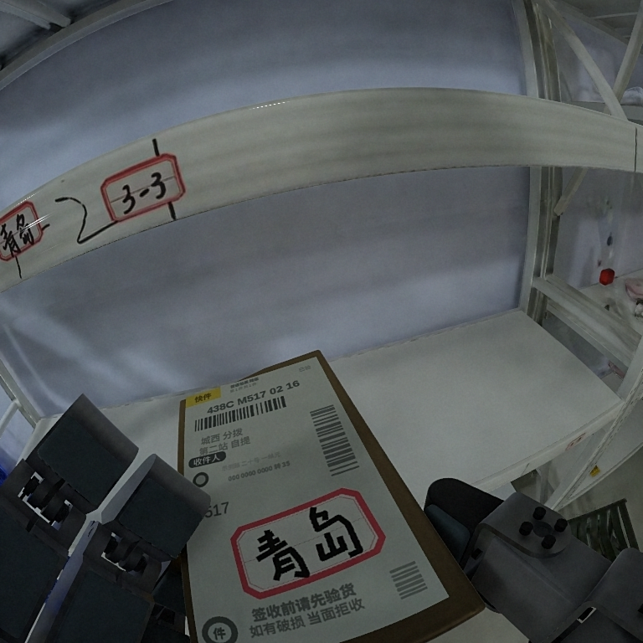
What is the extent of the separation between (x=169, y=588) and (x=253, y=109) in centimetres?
21.5

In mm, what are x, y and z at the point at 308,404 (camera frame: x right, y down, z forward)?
(-6, 37, 139)

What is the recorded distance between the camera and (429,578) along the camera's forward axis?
0.216 feet

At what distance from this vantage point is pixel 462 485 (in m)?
0.093

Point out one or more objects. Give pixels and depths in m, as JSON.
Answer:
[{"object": "green stool", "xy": [594, 526], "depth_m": 0.685}]

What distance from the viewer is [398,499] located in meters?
0.091

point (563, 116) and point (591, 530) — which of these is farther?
point (591, 530)

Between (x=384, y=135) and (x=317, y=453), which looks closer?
(x=317, y=453)

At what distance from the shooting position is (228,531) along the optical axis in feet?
0.295

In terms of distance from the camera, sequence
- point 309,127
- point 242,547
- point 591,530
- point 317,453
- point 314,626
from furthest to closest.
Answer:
point 591,530 → point 309,127 → point 317,453 → point 242,547 → point 314,626

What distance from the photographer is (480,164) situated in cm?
17.0

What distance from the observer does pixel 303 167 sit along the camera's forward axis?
0.158m

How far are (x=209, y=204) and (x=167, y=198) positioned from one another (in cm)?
2.4

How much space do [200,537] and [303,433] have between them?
5.8 centimetres

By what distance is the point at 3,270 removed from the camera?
0.467 feet

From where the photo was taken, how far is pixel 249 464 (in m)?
0.115

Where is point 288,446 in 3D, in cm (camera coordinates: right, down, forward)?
(-1.3, 4.9, 12.0)

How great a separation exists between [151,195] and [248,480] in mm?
148
